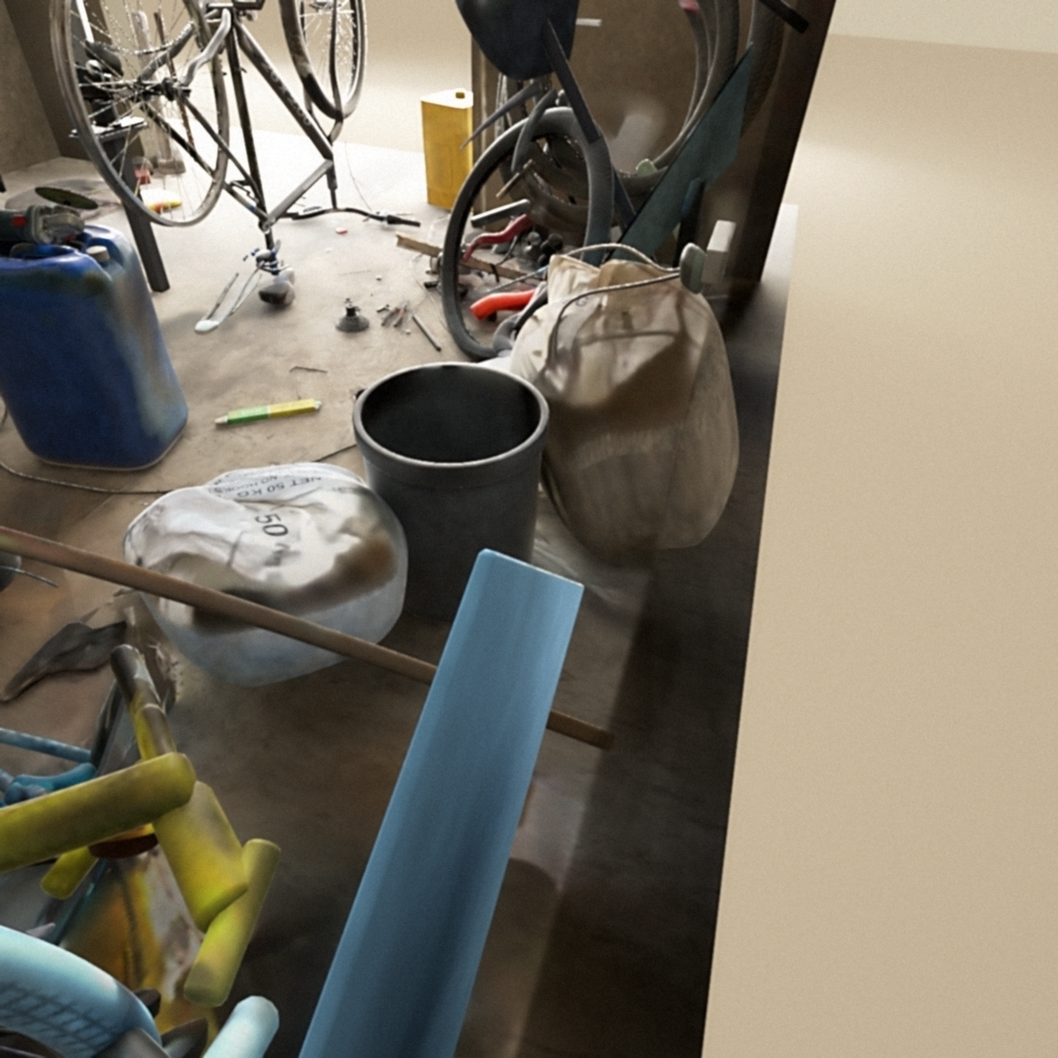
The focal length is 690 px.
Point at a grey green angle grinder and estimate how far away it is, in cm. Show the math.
Location: (48, 221)
Opposite edges: (47, 245), (50, 186)
Apparent size = sqrt((50 - 47)**2 + (245 - 186)**2) = 59 px
True size ~ 10.7 cm
Depth = focal length * true size / apparent size = 690 * 10.7 / 59 = 125.1 cm
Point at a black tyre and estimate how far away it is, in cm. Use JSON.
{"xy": [470, 188], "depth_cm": 199.7}
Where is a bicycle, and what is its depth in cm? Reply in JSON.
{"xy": [210, 21], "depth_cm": 178.6}
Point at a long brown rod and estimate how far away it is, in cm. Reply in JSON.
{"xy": [143, 583], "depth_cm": 77.7}
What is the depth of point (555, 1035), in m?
0.796
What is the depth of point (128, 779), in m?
0.714
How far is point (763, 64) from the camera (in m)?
1.541
